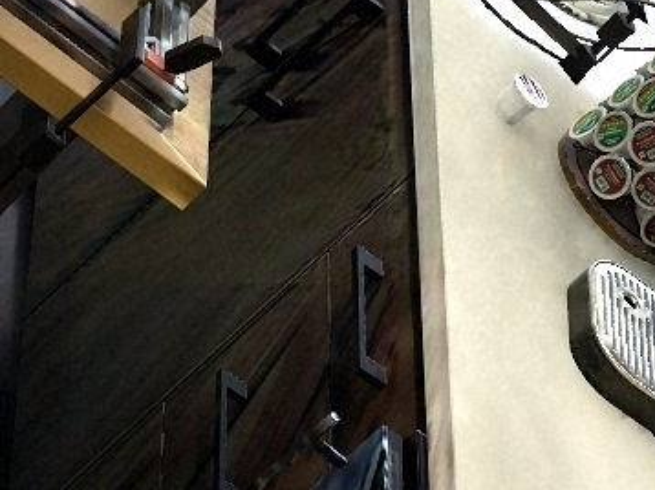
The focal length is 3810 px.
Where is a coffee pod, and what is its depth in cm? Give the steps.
Location: (516, 95)
Endpoints: (503, 118), (537, 84)
Apparent span = √((537 - 503)² + (118 - 84)²) = 48 px
Real span ≈ 5.7 cm
Depth = focal length × real span / apparent span = 3810 × 5.7 / 48 = 452.4 cm
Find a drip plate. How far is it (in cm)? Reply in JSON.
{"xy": [632, 328], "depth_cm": 409.8}
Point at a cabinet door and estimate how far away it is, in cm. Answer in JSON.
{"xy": [268, 187], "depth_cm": 447.0}
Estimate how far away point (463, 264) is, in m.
3.998
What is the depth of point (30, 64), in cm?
390.8
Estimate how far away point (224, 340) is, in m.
4.323
